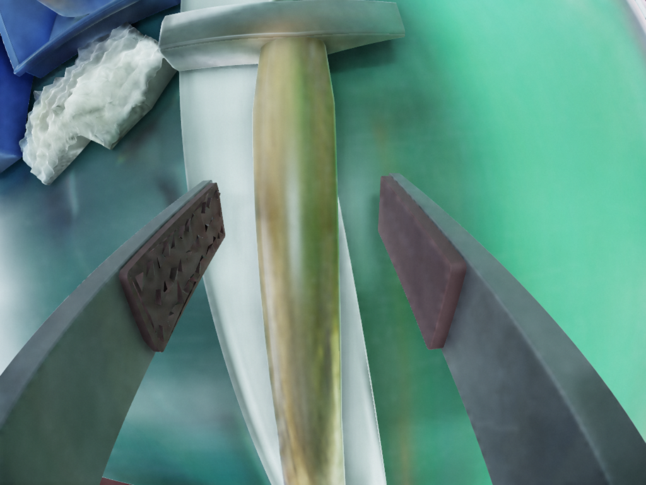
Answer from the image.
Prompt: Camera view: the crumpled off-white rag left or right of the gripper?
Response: left

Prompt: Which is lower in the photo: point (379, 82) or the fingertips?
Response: The fingertips

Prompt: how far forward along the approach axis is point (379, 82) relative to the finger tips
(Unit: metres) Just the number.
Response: 0.058

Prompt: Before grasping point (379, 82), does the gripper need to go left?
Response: No

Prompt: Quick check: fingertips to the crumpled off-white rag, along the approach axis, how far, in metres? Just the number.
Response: 0.048

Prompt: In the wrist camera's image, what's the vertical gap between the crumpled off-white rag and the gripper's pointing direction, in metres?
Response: up 0.055

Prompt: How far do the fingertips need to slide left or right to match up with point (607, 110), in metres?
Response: right 0.220

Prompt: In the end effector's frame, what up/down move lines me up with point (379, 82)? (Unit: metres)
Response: up 0.043

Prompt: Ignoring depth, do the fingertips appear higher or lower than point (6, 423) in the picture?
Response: Higher

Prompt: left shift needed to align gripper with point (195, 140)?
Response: Yes

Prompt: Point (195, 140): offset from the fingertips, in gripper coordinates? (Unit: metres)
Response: left 0.047 / up 0.020 / forward 0.034

